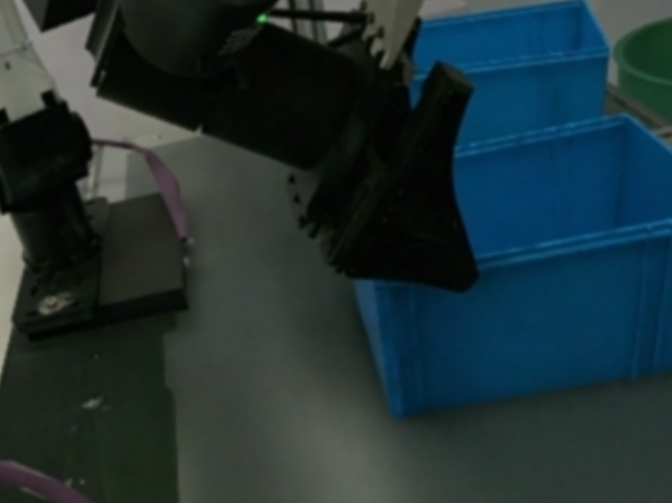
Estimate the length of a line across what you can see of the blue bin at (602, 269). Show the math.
Actual span ≈ 17.2 cm
Edges: (527, 132), (574, 385)
Span in the image = √((574 - 527)² + (385 - 132)²) = 257 px
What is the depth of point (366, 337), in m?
0.56
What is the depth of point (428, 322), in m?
0.44
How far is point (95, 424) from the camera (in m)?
0.54
